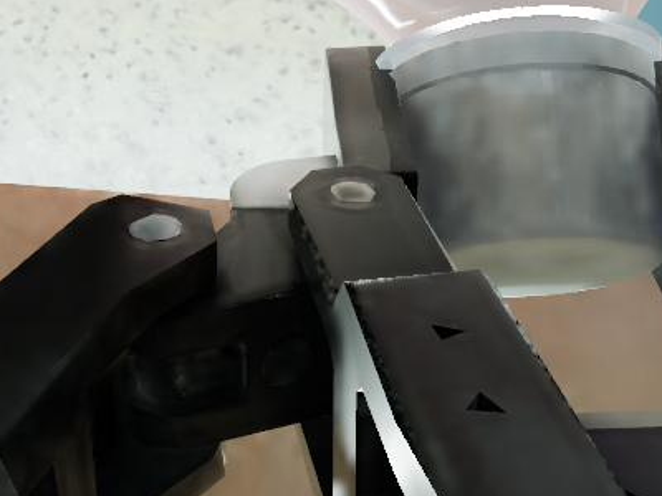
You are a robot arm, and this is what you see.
Is the camera more than 30 centimetres away from the spot at pixel (328,28)? Reply YES or NO. Answer: YES.
Is the spot at pixel (427,53) farther from the camera than the spot at pixel (628,486)? Reply YES or NO. Answer: YES.
Distance from the spot at pixel (328,28) to the spot at pixel (427,53)? Answer: The straight-line distance between the spot at pixel (427,53) and the spot at pixel (328,28) is 43.6 centimetres.
From where this photo was taken, how far away is the spot at pixel (439,81)? Answer: The z-distance from the camera to the spot at pixel (439,81) is 14.9 centimetres.
Can you tell if the spot at pixel (623,86) is closer to the camera than the spot at pixel (525,429)? Reply YES or NO. Answer: NO.
From the viewpoint of this shot, is the spot at pixel (374,442) under 7 centimetres away? Reply YES or NO. Answer: NO.
How far is it from the spot at pixel (525,429) over to the spot at pixel (628,486)? Answer: The real-world distance between the spot at pixel (525,429) and the spot at pixel (628,486) is approximately 1.1 centimetres.
